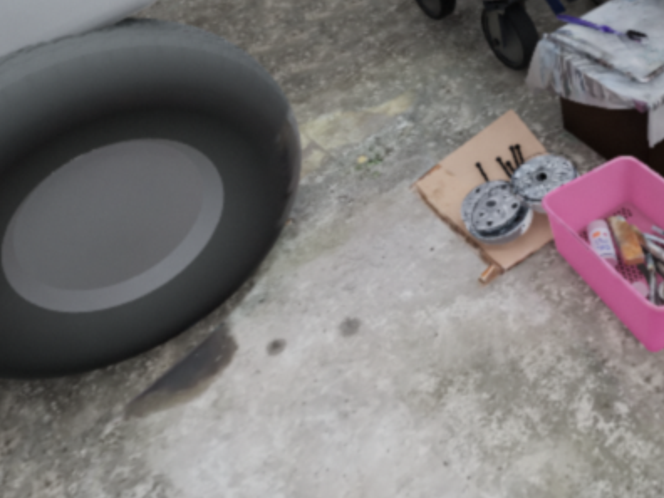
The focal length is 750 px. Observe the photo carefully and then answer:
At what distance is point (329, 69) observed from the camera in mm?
2044

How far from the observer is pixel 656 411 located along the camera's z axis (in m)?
1.164

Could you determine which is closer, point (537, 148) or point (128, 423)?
point (128, 423)

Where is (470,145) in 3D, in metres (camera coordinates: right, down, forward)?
(0.313, -0.235, 1.679)

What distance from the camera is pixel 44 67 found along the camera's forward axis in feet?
3.363

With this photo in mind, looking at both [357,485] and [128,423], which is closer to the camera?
[357,485]

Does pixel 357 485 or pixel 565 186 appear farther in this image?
pixel 565 186

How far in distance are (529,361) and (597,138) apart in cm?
52.2

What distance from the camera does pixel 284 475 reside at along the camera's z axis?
130.5 centimetres

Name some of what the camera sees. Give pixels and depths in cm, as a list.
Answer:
- pink plastic basket (624, 191): 142.1 cm

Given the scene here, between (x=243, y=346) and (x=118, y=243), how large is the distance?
32.6cm

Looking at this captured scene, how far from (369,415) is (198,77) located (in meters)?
0.632

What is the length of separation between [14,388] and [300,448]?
0.665 meters

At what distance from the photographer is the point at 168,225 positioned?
138.7 cm

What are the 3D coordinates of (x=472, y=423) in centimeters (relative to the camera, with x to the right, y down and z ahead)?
(23.3, 28.9, 125.4)

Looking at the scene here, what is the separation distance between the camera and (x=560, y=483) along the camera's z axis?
114.4 centimetres

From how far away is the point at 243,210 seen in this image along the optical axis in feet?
4.657

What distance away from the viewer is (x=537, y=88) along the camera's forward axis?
62.76 inches
